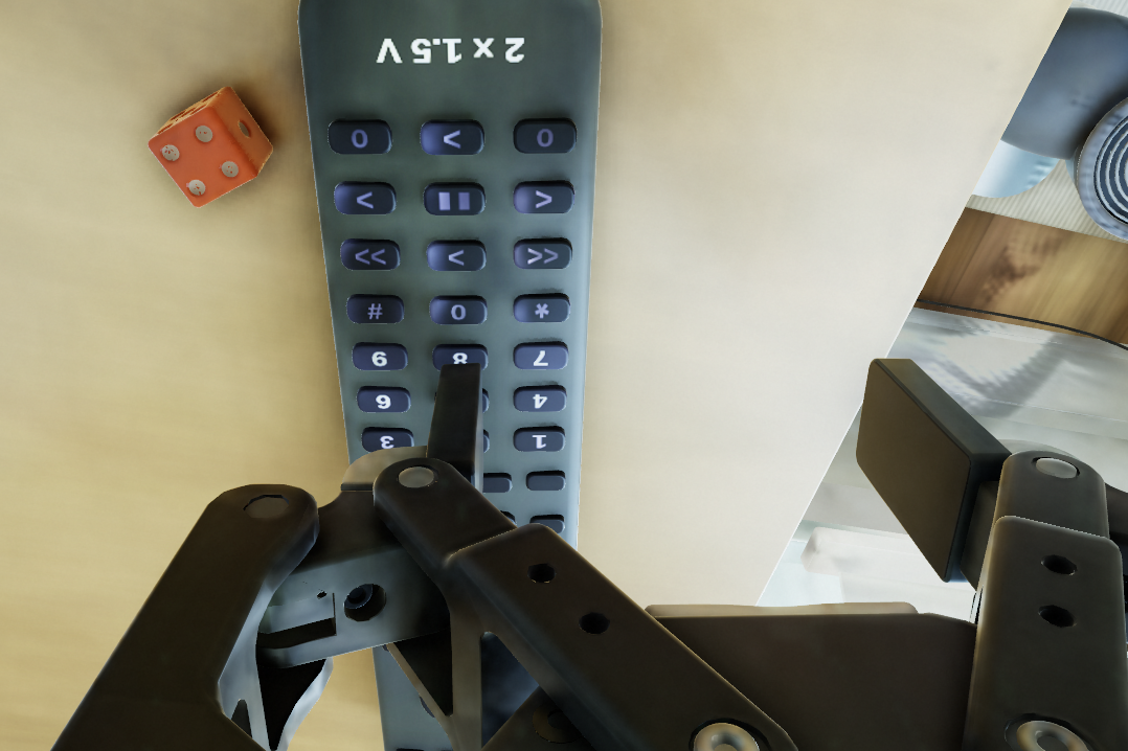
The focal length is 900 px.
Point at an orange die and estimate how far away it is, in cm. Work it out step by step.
Position in the image: (210, 165)
Edge pixels: (170, 177), (254, 119)
Span in the image = √((254 − 170)² + (177 − 119)²) = 102 px
True span ≈ 1.9 cm
Depth = focal length × true span / span in the image = 900 × 1.9 / 102 = 16.8 cm
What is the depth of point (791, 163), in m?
0.174
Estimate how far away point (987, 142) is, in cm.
17.2
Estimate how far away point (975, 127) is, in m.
0.170
